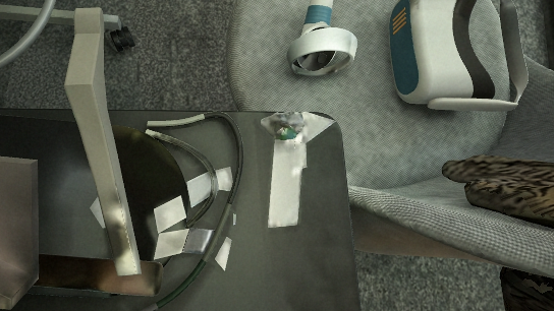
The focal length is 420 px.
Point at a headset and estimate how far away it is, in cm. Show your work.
Pixel: (419, 23)
Endpoints: (389, 48), (522, 48)
Apparent size = 522 − 389 = 133 px
Real size ≈ 19.1 cm
Distance from the camera = focal length × real size / apparent size = 420 × 19.1 / 133 = 60.3 cm
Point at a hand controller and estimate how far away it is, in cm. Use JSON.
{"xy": [315, 57], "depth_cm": 62.3}
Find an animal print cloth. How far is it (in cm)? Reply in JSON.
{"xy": [486, 180], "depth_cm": 37.4}
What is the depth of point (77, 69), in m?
0.155
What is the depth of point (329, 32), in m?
0.549
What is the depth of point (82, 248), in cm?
26.7
